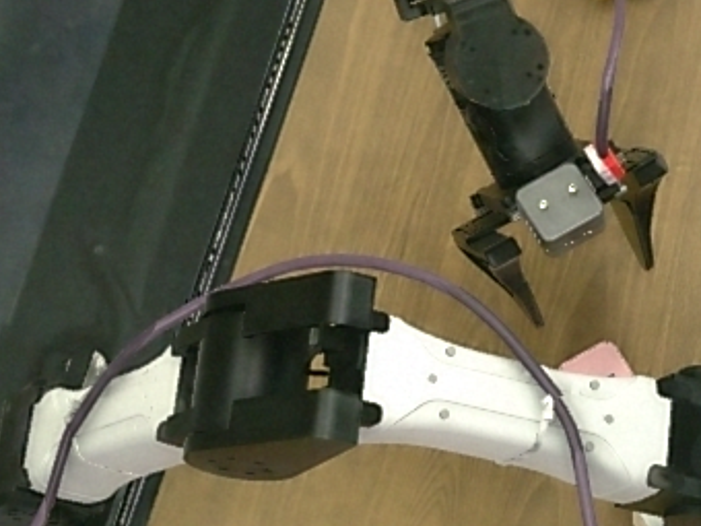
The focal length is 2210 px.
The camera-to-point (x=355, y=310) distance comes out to 3.7ft.
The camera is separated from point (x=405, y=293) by 5.1ft.
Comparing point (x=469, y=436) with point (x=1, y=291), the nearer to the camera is point (x=469, y=436).
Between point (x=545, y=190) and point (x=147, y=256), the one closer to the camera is point (x=545, y=190).
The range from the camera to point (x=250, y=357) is 3.8ft.
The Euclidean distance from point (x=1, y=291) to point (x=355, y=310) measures 1.7ft.
